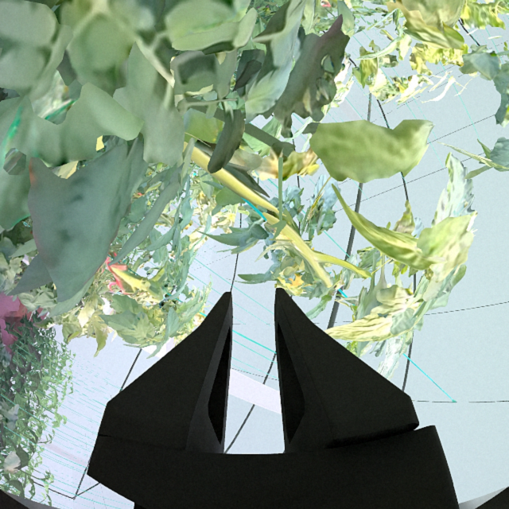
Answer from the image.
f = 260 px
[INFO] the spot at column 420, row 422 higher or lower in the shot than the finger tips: Lower.
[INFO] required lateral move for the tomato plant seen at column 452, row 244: Right.
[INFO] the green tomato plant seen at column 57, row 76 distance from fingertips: 15.8 cm.
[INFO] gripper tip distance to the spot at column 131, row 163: 10.8 cm.
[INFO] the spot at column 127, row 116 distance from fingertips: 10.6 cm.
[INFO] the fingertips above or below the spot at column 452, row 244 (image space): Below.
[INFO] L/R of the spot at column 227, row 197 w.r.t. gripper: Left.
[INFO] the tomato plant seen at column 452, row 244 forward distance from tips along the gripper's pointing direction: 1.7 cm.
